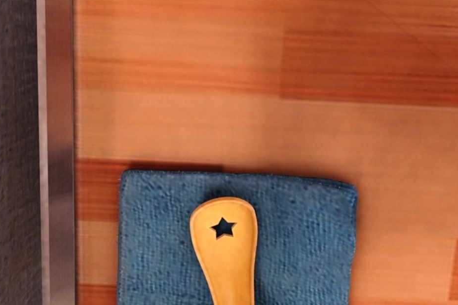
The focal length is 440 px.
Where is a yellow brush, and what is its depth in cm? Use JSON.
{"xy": [233, 261], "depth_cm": 18.9}
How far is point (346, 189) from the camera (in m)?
0.19
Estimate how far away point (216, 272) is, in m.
0.19
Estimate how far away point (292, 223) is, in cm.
19.0
